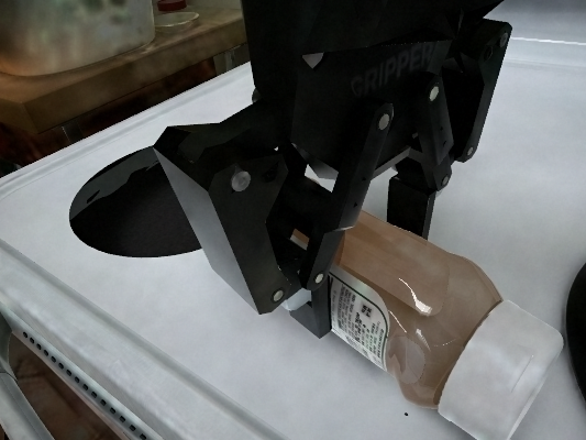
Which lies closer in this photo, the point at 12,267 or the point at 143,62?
the point at 12,267

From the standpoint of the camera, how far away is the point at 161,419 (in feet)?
0.628

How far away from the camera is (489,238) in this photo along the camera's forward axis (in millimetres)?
272

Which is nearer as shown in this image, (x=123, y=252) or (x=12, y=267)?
(x=12, y=267)

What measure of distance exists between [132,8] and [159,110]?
11.48 inches

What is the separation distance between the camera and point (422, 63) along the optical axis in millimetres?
130

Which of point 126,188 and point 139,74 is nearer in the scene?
point 126,188

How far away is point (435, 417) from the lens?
0.603 feet

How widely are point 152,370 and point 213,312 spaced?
48 millimetres

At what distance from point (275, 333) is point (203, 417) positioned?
0.059 m

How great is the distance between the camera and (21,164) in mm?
799

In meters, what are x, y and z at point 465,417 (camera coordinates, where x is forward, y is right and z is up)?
(0.146, 0.062, -0.071)

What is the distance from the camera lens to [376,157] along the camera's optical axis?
0.126 m

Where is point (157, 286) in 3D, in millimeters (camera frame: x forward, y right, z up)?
(265, -86, -42)

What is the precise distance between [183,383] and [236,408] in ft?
0.095

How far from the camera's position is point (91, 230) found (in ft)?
1.385

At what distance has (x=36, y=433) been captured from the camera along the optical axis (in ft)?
0.866
